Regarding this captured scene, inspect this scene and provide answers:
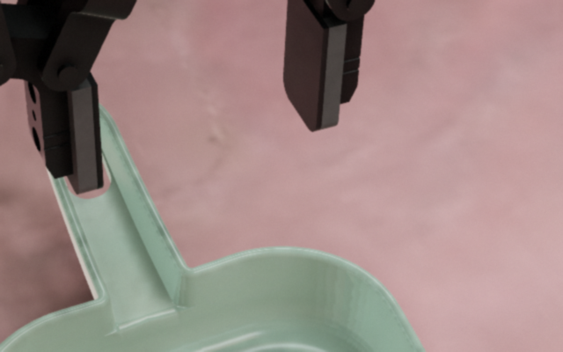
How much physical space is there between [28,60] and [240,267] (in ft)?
0.50

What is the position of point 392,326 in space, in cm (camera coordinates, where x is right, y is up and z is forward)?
(3.4, -4.7, 54.5)

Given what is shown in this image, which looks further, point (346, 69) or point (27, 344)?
point (27, 344)

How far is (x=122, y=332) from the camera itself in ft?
1.79

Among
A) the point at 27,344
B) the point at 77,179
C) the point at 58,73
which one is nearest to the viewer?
the point at 58,73

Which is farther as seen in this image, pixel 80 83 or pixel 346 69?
pixel 346 69

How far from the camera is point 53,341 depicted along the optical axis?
53.6 cm

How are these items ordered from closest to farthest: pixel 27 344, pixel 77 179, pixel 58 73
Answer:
pixel 58 73, pixel 77 179, pixel 27 344

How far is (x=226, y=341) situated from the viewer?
1.848 ft

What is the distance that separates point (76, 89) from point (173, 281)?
0.14 metres

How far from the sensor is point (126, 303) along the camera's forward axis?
552 mm

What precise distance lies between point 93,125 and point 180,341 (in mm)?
140

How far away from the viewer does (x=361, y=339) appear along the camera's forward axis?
1.841ft

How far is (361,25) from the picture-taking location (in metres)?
0.46

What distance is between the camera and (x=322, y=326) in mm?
567

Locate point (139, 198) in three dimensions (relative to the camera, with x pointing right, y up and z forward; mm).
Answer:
(-45, -7, 563)

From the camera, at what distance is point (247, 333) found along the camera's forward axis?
0.57m

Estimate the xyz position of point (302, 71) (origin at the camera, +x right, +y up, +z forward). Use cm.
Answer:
(0.5, 2.8, 46.8)

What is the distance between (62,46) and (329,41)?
74 millimetres

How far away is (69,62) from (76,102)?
14 millimetres

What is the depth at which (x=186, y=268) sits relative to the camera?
1.792 ft

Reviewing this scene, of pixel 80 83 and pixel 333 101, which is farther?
pixel 333 101

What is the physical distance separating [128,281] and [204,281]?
0.03 metres
